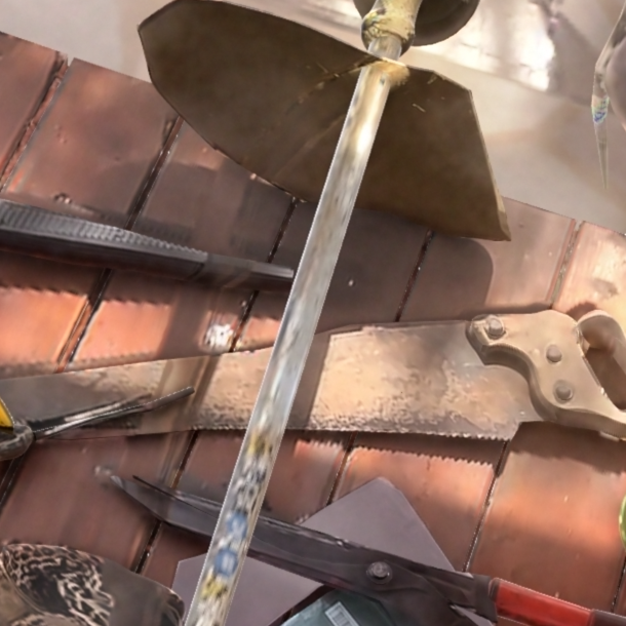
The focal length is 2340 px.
So how far away from us is the rusty hand saw at (459, 369) in this picture in metres?
About 1.77 meters.
Tell me the distance from the viewpoint to the garden shears at (397, 586). In metres, please.
I'd estimate 1.63 meters.
how far away is the grass trimmer at (344, 100) from the camera in this shot
In metres, please.
Approximately 1.82 meters.
depth from camera for pixel (448, 151)
In metres, please.
Roughly 1.82 meters from the viewpoint.
